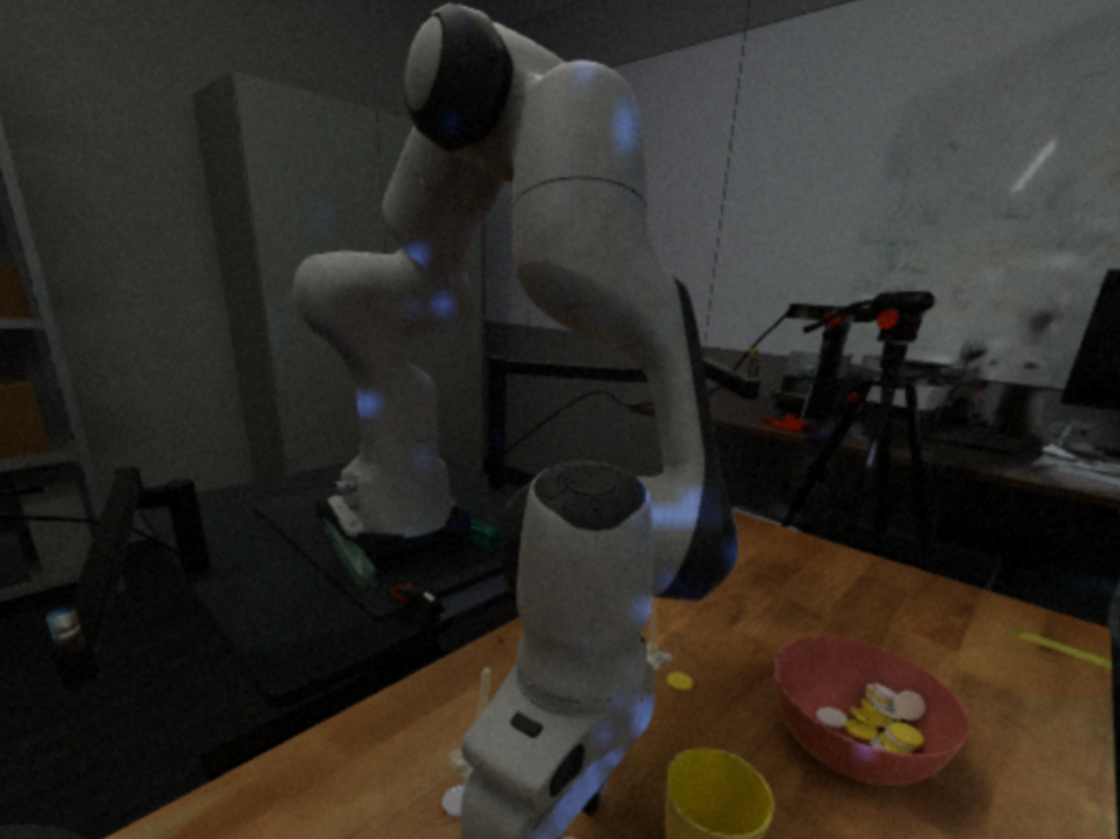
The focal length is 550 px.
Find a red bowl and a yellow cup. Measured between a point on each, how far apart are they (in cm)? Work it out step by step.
Red bowl: at (817, 668), depth ~ 62.3 cm
Yellow cup: at (709, 802), depth ~ 44.7 cm
Difference in the image plane ~ 17.7 cm
Depth difference = 62.3 - 44.7 = 17.6 cm
Straight-line distance = sqrt(difference in the image plane**2 + depth difference**2) = sqrt(17.7**2 + 17.6**2) = 25.0 cm
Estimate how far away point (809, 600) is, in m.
0.82
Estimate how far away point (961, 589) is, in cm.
86.7
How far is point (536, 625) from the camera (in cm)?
33.4
